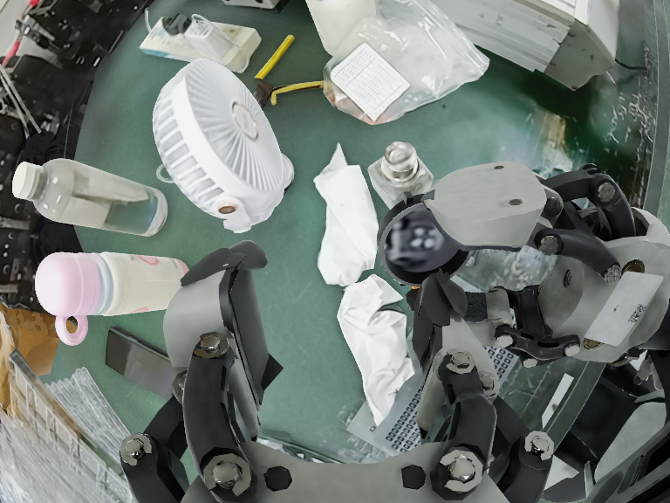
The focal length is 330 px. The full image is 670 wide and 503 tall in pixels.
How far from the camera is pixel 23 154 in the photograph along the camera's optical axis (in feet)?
1.156

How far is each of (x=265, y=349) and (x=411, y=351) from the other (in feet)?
0.879

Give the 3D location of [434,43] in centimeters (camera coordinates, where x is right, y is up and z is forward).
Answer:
(11.1, 23.1, 30.0)

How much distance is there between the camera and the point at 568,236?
0.308ft

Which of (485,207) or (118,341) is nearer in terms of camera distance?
(485,207)

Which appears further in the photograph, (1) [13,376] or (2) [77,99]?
(2) [77,99]

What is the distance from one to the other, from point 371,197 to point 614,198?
0.277 m

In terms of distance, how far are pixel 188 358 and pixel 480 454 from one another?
7.6cm

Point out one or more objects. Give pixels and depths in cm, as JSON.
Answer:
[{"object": "clear water bottle", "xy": [91, 195], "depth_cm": 28.3}, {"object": "pink capped flask", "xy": [141, 293], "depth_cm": 31.1}, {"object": "labelled plastic bag", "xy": [378, 55], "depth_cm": 32.6}, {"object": "white cloth", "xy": [379, 327], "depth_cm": 34.7}, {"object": "white desk fan", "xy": [200, 100], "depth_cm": 20.6}]

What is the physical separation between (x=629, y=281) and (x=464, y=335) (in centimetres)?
8.3

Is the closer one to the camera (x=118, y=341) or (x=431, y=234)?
(x=431, y=234)

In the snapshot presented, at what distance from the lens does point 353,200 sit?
1.190ft

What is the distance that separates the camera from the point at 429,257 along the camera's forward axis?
0.526 feet

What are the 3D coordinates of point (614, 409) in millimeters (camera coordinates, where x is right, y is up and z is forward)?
(692, -390, 530)

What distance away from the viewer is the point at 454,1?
0.915 ft

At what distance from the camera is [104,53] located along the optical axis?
1.596 ft

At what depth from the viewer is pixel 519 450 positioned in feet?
0.199

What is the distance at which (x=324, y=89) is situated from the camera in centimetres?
36.4
